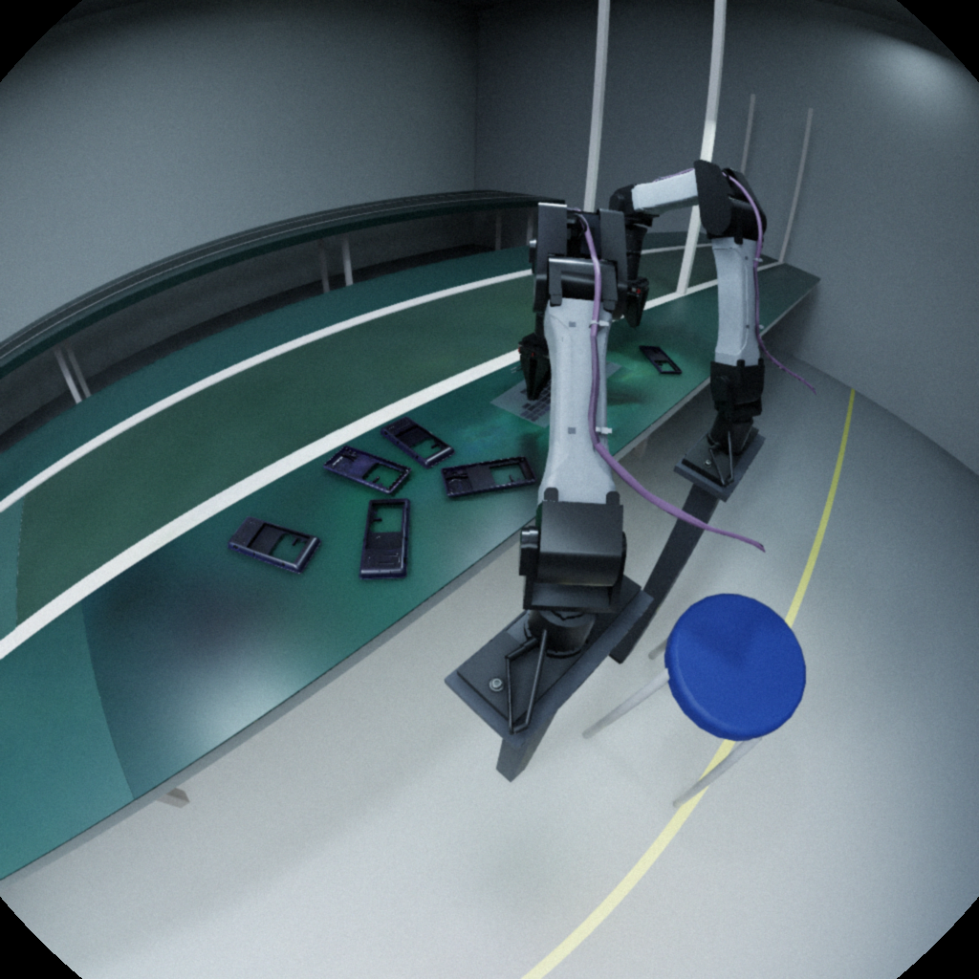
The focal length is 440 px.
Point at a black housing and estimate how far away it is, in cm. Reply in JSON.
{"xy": [377, 561], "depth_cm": 48.7}
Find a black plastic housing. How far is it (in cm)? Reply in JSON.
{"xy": [403, 439], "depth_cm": 66.4}
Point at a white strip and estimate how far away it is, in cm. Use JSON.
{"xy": [142, 552], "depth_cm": 48.3}
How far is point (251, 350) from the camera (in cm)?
93.3
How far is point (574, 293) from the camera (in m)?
0.390
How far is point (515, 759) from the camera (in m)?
0.734
